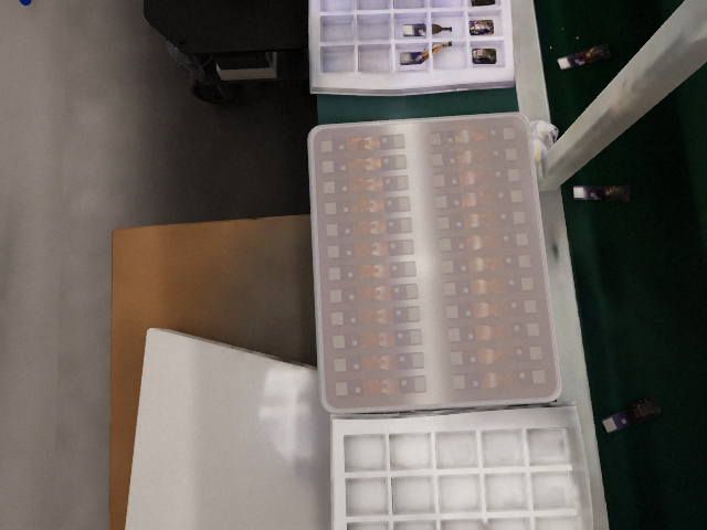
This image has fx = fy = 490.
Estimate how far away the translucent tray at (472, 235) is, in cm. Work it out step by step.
Physical size ≈ 39.9 cm
Edges: (426, 118), (442, 407)
Size in the image = √((442 − 426)² + (407 − 118)²) = 289 px
Depth = focal length × physical size ÷ size in the image = 490 × 39.9 ÷ 289 = 67.7 cm
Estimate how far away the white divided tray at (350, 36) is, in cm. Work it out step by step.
Physical size ≈ 32.7 cm
Edges: (309, 48), (512, 48)
Size in the image = 512 − 309 = 203 px
Depth = focal length × physical size ÷ size in the image = 490 × 32.7 ÷ 203 = 78.9 cm
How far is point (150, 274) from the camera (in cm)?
97.9
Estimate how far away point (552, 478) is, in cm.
64.1
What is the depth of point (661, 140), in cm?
77.2
